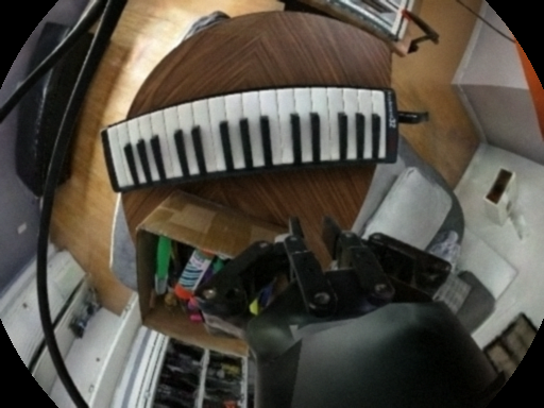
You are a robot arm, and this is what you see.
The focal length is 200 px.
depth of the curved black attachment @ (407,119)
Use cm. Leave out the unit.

21.3

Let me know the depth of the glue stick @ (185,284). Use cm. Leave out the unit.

23.9

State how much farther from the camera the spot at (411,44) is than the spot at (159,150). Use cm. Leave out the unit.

15.0

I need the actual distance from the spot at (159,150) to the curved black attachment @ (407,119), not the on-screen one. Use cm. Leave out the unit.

31.9

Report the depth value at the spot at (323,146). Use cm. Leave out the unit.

22.0

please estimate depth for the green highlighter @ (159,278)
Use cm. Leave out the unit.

24.2

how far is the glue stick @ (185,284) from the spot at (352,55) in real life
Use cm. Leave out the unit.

38.1

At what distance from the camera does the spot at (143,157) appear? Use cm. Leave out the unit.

21.2

